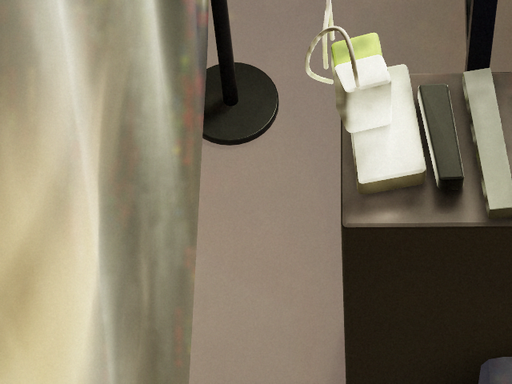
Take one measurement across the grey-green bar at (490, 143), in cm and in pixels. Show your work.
True size ≈ 3.0 cm
Endpoints: (474, 147), (504, 141)
Size in pixels = √((504 - 474)² + (147 - 141)²) = 31 px
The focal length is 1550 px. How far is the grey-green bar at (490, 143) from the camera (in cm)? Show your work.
Distance from the camera = focal length × true size / size in pixels = 1550 × 3.0 / 31 = 150.0 cm
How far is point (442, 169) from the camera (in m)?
1.537
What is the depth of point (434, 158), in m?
1.544
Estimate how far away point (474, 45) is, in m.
1.942
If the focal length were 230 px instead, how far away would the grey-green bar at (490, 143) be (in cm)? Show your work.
Distance from the camera = focal length × true size / size in pixels = 230 × 3.0 / 31 = 22.3 cm
